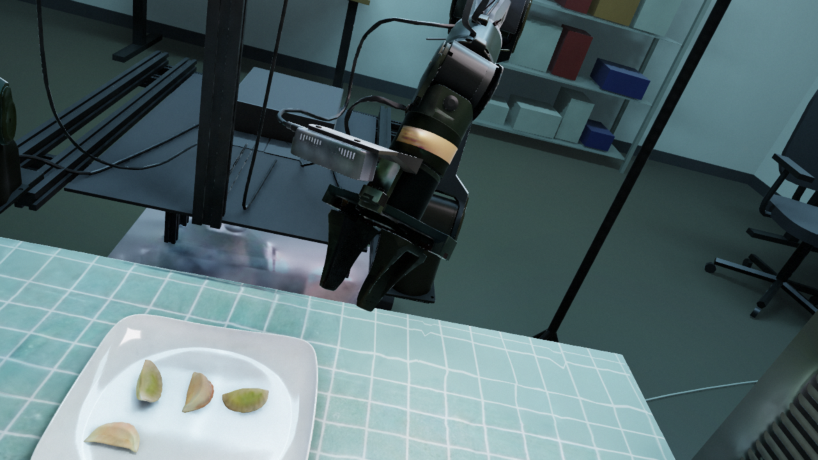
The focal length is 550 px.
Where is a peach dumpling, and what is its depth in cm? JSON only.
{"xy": [128, 432], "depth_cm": 50.8}
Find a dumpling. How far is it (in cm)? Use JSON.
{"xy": [147, 377], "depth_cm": 55.8}
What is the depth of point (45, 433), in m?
0.482
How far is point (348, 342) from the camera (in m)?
0.711
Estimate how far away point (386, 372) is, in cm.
68.3
